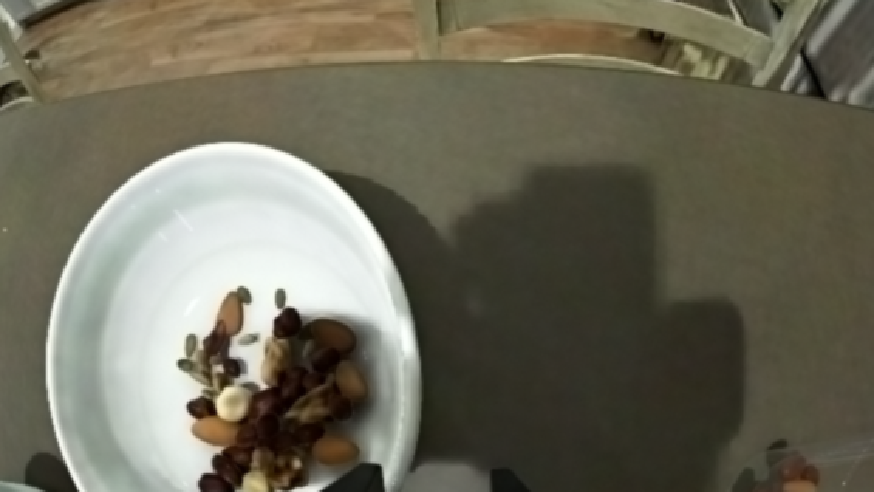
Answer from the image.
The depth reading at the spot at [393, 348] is 5.5 inches.
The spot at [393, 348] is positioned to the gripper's left.
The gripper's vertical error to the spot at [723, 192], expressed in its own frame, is 2.3 inches up.
